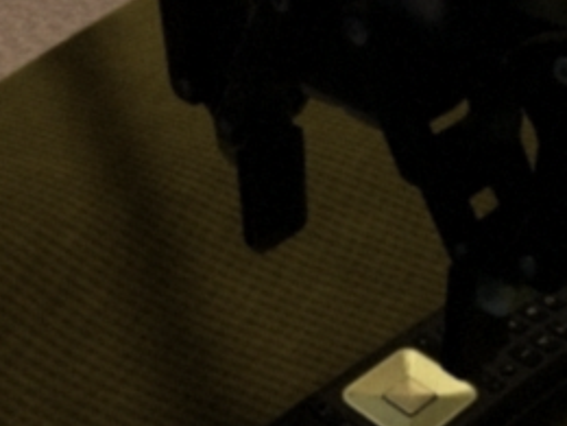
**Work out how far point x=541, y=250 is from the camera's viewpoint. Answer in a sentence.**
Seen from the camera, point x=541, y=250 lies at a depth of 214 mm.

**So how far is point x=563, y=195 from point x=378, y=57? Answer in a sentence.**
Taking depth into account, point x=563, y=195 and point x=378, y=57 are 51 mm apart.

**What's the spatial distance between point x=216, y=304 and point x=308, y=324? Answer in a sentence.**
As the crow flies, point x=216, y=304 to point x=308, y=324 is 38 mm.

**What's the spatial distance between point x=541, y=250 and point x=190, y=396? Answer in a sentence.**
Measured in 3D, the distance from point x=541, y=250 to point x=190, y=396 is 172 mm.

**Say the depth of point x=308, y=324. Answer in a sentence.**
The z-distance from the camera to point x=308, y=324 is 379 mm.

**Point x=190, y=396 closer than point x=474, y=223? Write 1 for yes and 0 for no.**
0

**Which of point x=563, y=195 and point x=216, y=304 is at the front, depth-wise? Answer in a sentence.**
Looking at point x=563, y=195 and point x=216, y=304, what sits nearer the lens is point x=563, y=195.

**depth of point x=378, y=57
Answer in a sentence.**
Seen from the camera, point x=378, y=57 lies at a depth of 221 mm.

